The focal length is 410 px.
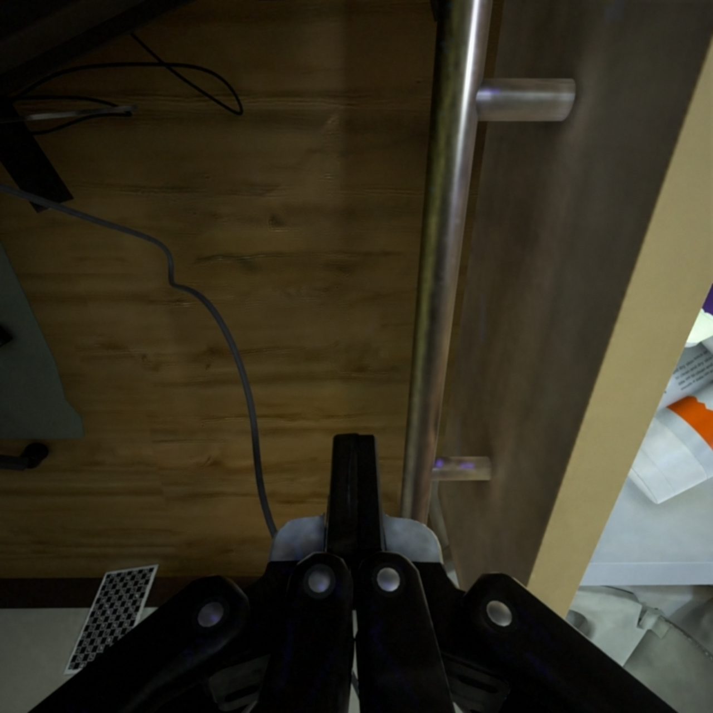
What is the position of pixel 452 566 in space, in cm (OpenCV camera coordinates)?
(19.5, 42.5, 83.1)

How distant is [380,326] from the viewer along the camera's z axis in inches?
37.53

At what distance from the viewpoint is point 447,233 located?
0.112m

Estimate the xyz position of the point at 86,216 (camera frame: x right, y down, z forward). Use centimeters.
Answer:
(-19.9, -10.3, 30.3)

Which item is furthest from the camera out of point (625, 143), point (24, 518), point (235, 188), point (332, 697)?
point (24, 518)

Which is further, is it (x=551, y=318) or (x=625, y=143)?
(x=551, y=318)

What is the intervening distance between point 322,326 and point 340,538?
0.877 metres

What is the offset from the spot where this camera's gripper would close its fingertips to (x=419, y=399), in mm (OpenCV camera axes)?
(22, -14, 21)

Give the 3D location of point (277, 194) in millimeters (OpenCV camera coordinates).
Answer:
(-156, -321, 810)

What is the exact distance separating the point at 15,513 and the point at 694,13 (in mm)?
1691

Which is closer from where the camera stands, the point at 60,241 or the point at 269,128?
the point at 269,128

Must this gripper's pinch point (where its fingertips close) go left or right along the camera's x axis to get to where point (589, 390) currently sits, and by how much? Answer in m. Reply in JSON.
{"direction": "right", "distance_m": 0.054}

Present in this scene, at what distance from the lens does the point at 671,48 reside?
70 mm

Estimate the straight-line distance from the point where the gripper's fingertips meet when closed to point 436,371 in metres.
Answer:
0.039

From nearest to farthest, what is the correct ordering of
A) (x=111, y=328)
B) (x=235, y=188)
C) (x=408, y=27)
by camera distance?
(x=408, y=27) → (x=235, y=188) → (x=111, y=328)

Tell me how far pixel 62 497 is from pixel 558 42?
60.08 inches

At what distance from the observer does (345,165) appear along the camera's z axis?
0.787m

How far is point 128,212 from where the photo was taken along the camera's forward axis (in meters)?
0.824

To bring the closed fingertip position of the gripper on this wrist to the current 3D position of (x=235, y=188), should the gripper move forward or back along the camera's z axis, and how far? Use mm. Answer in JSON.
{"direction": "forward", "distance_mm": 686}

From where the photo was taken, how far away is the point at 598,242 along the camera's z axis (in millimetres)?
92

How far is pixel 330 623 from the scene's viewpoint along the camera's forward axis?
6.7cm

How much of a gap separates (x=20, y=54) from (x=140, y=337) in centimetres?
53.5

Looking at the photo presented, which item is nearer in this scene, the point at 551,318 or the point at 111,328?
the point at 551,318

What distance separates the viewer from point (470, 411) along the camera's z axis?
191 millimetres

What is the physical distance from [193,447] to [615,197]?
1.187 m

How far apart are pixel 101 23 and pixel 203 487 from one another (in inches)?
41.80

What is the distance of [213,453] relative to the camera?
1137 mm
